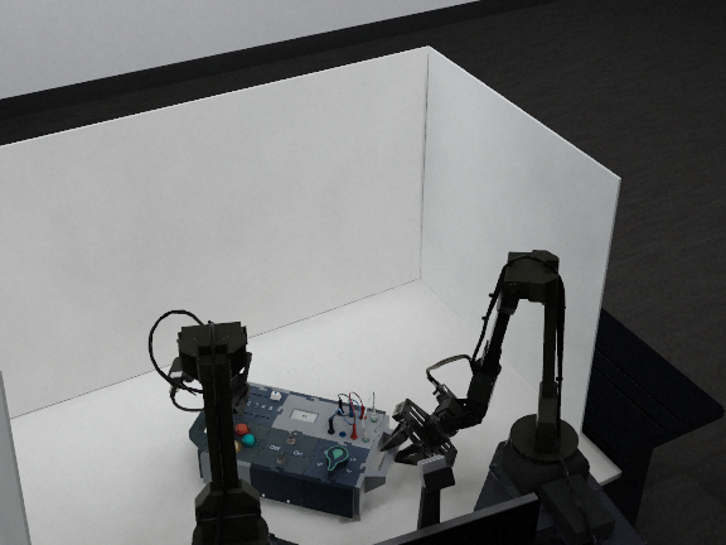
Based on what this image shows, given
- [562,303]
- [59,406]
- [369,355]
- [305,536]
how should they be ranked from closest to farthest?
1. [562,303]
2. [305,536]
3. [59,406]
4. [369,355]

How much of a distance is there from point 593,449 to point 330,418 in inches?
21.30

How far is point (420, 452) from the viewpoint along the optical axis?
6.476 feet

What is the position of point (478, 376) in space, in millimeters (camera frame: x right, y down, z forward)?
(198, 179, 1819)

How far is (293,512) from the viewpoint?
1.987 meters

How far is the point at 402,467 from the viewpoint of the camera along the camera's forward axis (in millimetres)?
2085

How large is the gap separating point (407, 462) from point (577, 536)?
1.209ft

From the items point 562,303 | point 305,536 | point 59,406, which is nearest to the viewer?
point 562,303

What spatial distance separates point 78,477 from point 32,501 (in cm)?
9.7

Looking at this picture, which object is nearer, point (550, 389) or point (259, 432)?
point (550, 389)

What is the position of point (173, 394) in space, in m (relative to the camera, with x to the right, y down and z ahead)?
(-0.345, 0.222, 1.933)

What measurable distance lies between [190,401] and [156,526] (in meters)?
0.341

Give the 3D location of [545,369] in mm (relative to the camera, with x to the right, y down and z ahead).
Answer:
(309, 163, 1794)

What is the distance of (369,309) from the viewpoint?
2.502 meters

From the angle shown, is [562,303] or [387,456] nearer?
[562,303]

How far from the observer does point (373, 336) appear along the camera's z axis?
95.29 inches

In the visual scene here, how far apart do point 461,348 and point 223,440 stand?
2.976 ft

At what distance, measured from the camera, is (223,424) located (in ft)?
5.174

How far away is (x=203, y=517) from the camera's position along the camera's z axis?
5.446ft

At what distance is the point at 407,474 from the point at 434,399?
0.228 meters

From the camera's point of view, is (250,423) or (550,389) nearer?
(550,389)

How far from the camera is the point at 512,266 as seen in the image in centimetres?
171.6

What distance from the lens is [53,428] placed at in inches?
85.27
